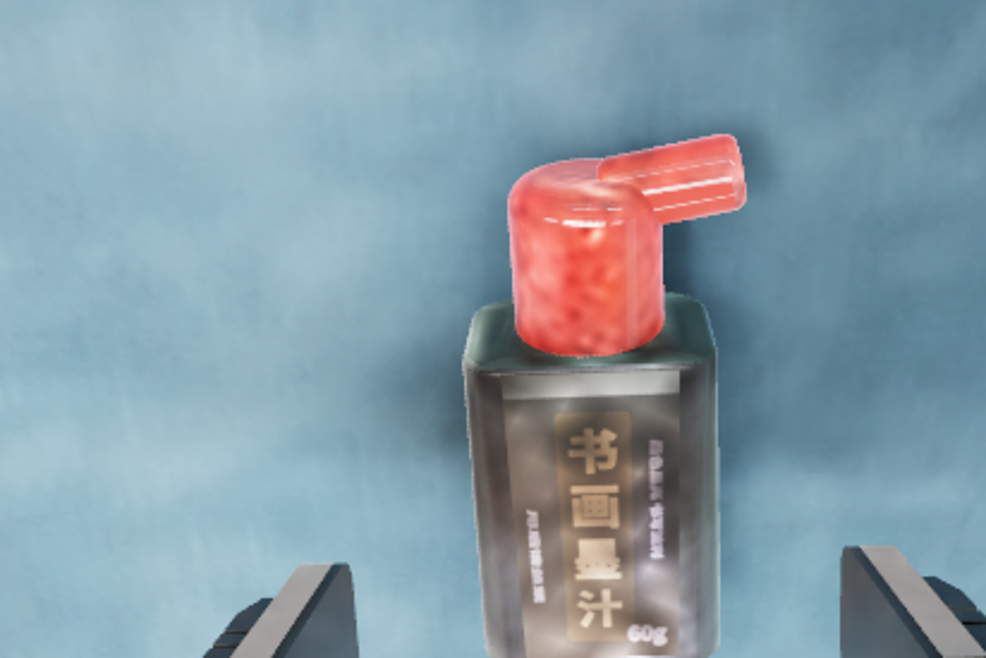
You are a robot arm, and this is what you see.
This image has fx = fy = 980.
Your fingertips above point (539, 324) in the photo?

No.

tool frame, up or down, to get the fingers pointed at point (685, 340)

Shift up.

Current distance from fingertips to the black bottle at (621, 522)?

1.2 inches in a straight line.

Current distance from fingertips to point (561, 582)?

1.4 inches in a straight line.

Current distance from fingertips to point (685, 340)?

1.9 inches in a straight line.

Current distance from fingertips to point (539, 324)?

1.9 inches in a straight line.

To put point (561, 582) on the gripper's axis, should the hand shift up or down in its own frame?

Go down.

